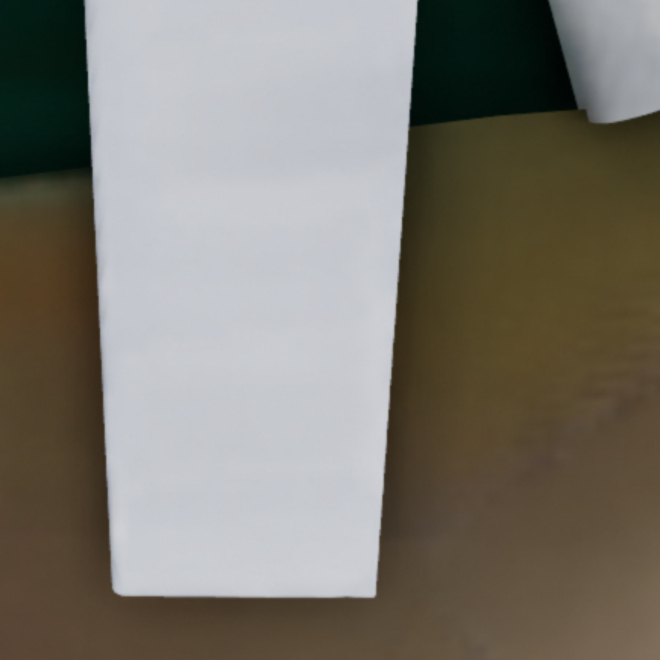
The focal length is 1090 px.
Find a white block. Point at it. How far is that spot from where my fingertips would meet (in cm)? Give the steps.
Where the fingertips would meet: at (241, 342), depth ~ 9.7 cm
White block: at (240, 175), depth ~ 15.7 cm
Forward = object depth - fingertip depth = 15.7 - 9.7 = 6.0 cm
Right of the fingertips ~ 0.0 cm
Down from the fingertips ~ -2.4 cm
Distance = sqrt(forward**2 + right**2 + down**2) = sqrt(6.0**2 + 0.0**2 + (-2.4)**2) = 6.5 cm
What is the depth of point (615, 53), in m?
0.160
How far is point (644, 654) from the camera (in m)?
0.210
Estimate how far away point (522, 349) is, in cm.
18.7
